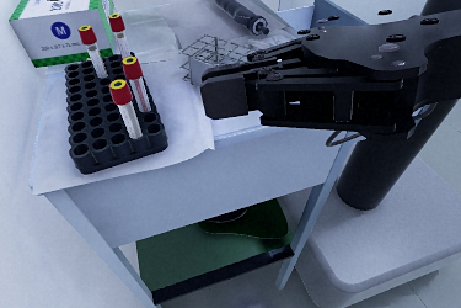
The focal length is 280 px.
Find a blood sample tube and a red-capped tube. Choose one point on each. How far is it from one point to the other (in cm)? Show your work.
Blood sample tube: at (91, 48), depth ≈ 32.2 cm
Red-capped tube: at (121, 85), depth ≈ 23.0 cm
Gap across the image ≈ 9.0 cm
Depth gap = 32.2 − 23.0 = 9.2 cm
Distance = √(gap across the image² + depth gap²) = √(9.0² + 9.2²) = 12.9 cm
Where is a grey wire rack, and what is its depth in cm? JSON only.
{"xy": [200, 67], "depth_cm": 33.9}
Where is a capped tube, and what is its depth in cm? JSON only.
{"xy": [133, 128], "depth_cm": 26.4}
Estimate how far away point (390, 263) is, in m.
0.712
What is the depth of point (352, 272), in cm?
70.0
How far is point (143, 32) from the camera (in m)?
0.485
